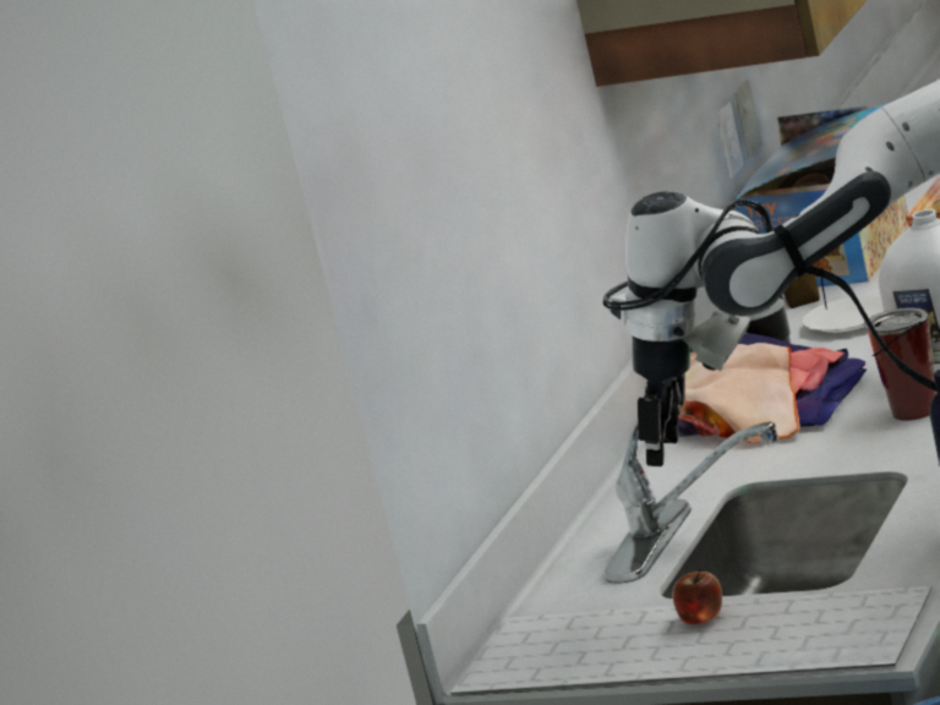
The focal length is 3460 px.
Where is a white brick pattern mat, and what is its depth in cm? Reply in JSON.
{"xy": [805, 648], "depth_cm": 425.6}
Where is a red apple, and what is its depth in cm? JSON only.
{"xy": [694, 588], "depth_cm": 437.9}
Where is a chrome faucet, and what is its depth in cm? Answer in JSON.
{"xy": [633, 476], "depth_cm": 466.9}
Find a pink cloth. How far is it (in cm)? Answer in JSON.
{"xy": [803, 362], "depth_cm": 512.8}
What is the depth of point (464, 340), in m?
4.58
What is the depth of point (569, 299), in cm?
493.4
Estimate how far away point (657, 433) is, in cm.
440.2
